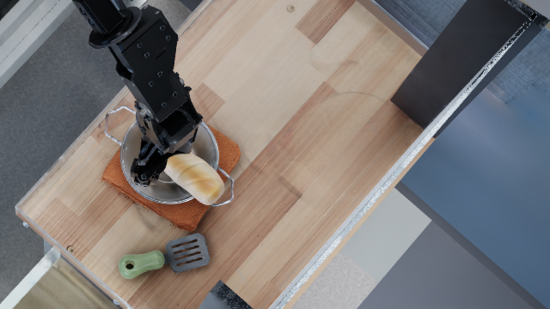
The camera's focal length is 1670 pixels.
Camera distance of the spatula at column 141, row 266? Measure in cm. Round it. Just the number.
Answer:
160
what is distance between the spatula at column 141, row 266 and the bread at column 189, row 165
Measure in cm. Round it. Just the number.
Answer:
11
How far is the point at column 467, row 284 from where the picture was taken? Measure in cm. Round it. Just the number.
Answer:
218
distance camera the bread at column 189, row 165
Measure in cm. Round it. Just the number.
Answer:
159
camera to the point at column 158, row 277 distance pls
Measure in cm. Round it. Just the number.
Answer:
161
Work out how far the point at column 376, row 142 is from the camera's viewpoint. Measure in cm. Round it. Just the number.
Answer:
167
